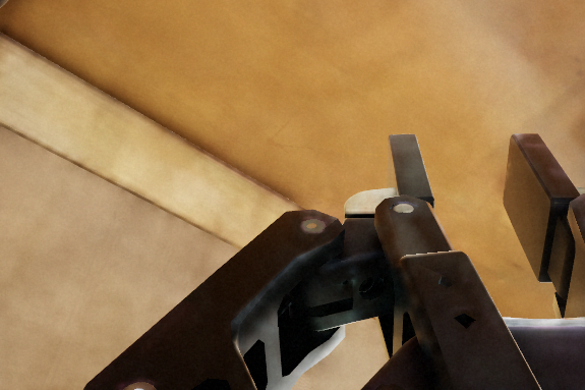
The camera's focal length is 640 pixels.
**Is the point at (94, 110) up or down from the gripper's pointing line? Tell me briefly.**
The gripper should go down.

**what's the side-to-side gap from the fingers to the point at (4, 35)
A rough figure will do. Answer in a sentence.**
The side offset from the fingertips to the point at (4, 35) works out to 18 cm to the left.

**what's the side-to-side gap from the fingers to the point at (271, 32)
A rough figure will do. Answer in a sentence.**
The side offset from the fingertips to the point at (271, 32) works out to 6 cm to the left.

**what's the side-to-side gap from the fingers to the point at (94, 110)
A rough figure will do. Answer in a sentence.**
The side offset from the fingertips to the point at (94, 110) works out to 14 cm to the left.

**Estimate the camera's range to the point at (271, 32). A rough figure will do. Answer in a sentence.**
Looking through the camera, the point at (271, 32) is about 28 cm away.

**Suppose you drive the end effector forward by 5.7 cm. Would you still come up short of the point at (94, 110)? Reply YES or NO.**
YES.

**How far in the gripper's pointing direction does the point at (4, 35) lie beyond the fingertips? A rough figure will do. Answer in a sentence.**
Measured along the approach axis, the fingertips are short of the point at (4, 35) by 12 cm.

